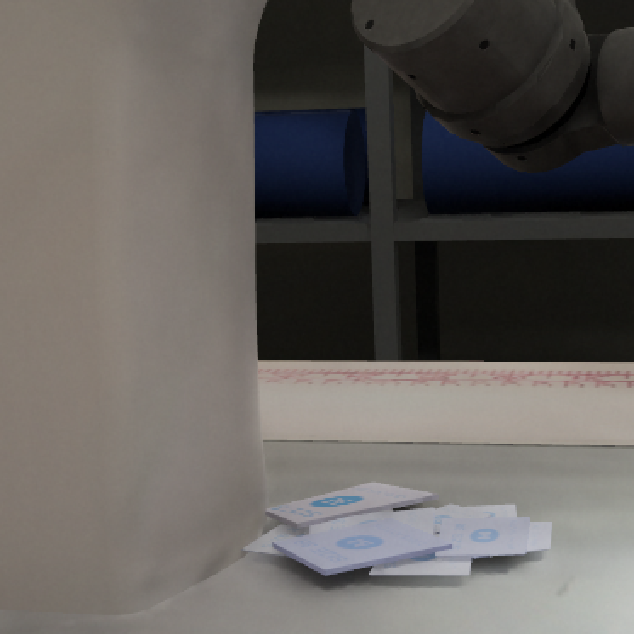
Question: If I'm looking through this camera, how far away is the label at pixel [310, 548]?
Answer: 11.8 inches

Question: If I'm looking through this camera, how far away is pixel [65, 140]?
Answer: 10.9 inches

Question: If I'm looking through this camera, how far away is pixel [599, 50]?
Answer: 23.9 inches

Question: If I'm looking through this camera, how far away is pixel [41, 578]?
Answer: 11.2 inches

Question: If I'm looking through this camera, how far away is pixel [158, 211]?
Answer: 11.2 inches

Question: If I'm looking through this camera, how far away is pixel [420, 476]?
Answer: 14.5 inches

Question: Compute the depth of pixel [106, 405] in camera coordinates.
Answer: 10.9 inches

Question: I'd like the distance from the camera to pixel [522, 85].
Answer: 22.6 inches

